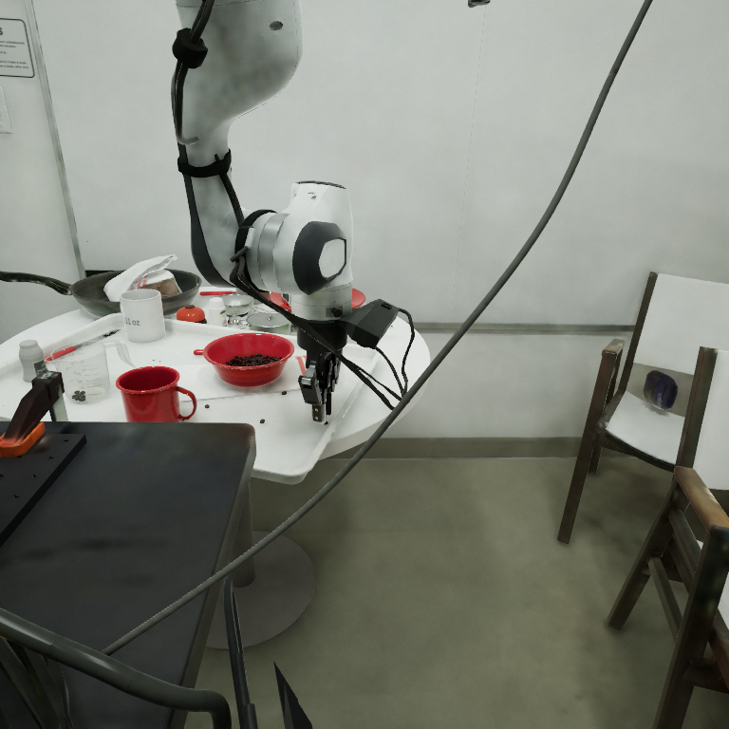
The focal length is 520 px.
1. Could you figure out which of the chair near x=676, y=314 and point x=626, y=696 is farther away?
The chair near x=676, y=314
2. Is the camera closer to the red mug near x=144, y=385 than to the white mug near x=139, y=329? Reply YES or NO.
YES
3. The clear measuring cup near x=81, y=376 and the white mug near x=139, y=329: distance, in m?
0.27 meters
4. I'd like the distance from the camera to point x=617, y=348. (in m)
1.50 meters
